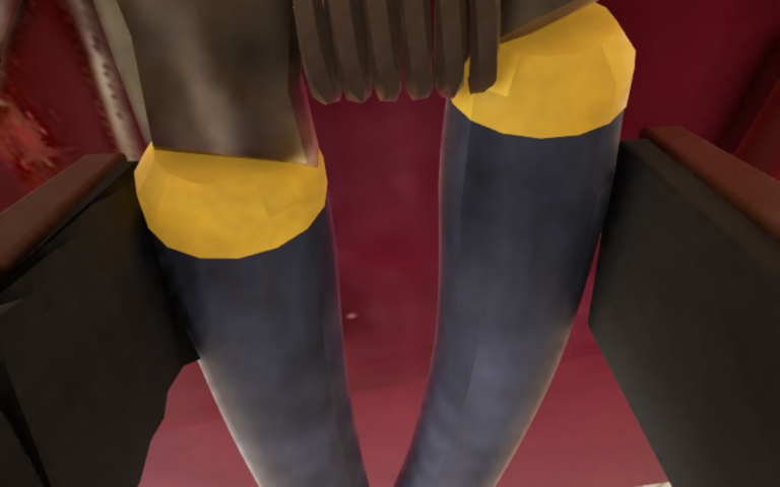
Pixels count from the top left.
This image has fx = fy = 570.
Q1. In order to align with the spot at (462,466), should the arm translate left or right? Tell me briefly.
A1. For the spot at (462,466), it's right.

Q2. In order to align with the spot at (765,131), should the arm translate left or right? Tell me briefly.
A2. For the spot at (765,131), it's right.

Q3. Moving forward 20 mm along where it's aimed, does the hand stay short of the spot at (765,131)?
A3. yes

Q4. How far does the spot at (448,433) sit from the gripper fingertips? Tell me briefly.
A4. About 39 mm.

Q5. What advance is still needed to bring the fingertips level with the spot at (462,466)? Tell me briefly.
A5. Roughly 6 mm ahead of the tips.

